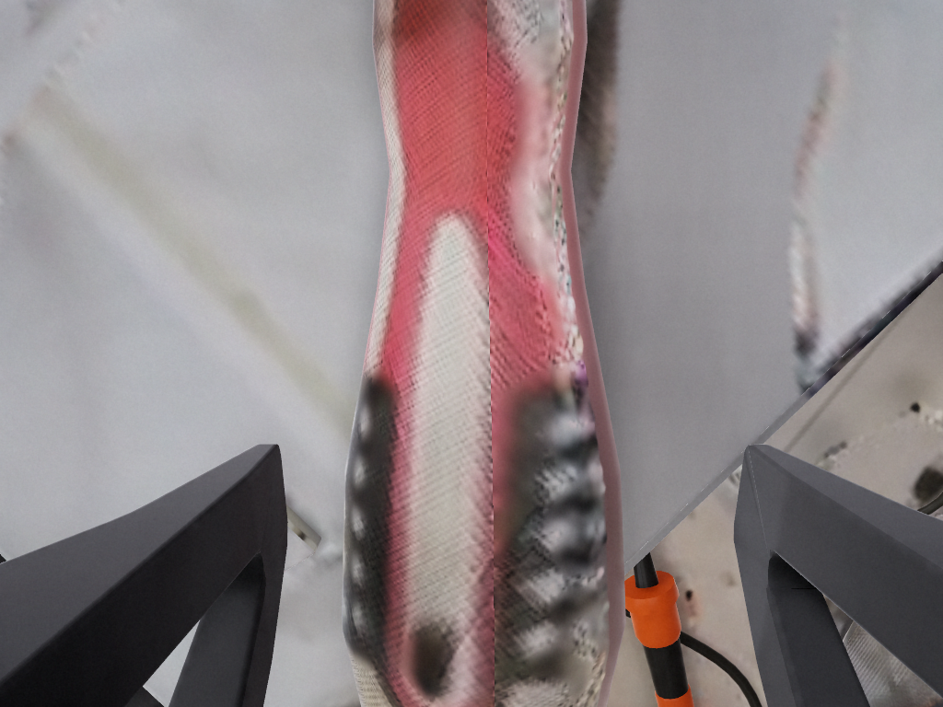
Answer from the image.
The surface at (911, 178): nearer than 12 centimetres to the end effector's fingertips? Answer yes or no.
yes
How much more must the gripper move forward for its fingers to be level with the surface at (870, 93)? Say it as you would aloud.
four centimetres
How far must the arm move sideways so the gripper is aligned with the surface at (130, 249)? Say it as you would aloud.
left six centimetres
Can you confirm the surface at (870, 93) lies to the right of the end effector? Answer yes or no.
yes
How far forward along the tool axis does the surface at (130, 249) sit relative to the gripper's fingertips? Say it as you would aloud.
four centimetres
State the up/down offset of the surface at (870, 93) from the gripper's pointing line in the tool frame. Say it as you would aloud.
up four centimetres
